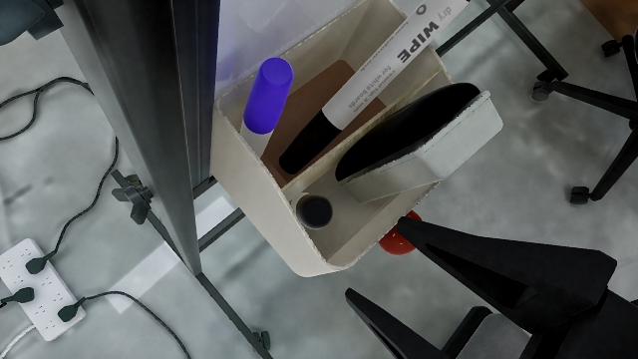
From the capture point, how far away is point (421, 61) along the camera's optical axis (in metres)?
0.256

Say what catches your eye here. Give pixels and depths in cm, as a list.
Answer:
- white marker pen (419, 36): 22.7 cm
- whiteboard eraser (439, 138): 21.5 cm
- white power strip (40, 286): 100.7 cm
- dark metal board stand (142, 55): 11.1 cm
- black swivel chair (573, 92): 142.6 cm

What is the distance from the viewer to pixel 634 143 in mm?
1394

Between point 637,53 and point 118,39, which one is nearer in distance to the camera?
point 118,39

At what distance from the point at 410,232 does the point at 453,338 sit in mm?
1083

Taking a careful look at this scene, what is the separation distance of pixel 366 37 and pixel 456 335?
3.481 feet

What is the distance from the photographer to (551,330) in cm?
18.7

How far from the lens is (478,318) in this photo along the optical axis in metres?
1.163

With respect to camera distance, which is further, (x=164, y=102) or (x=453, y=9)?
(x=453, y=9)

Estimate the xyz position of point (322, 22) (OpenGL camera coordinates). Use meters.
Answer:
(0.002, 0.079, -0.228)

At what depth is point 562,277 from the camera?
0.155m

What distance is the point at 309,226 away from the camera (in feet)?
0.682

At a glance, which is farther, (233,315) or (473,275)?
(233,315)

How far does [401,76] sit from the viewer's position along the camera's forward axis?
27.7 cm

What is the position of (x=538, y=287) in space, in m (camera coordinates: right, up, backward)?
(0.079, -0.039, -0.163)

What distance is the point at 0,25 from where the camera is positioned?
8.1cm

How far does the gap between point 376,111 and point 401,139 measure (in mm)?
92

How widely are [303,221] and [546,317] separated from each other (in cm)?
10.8
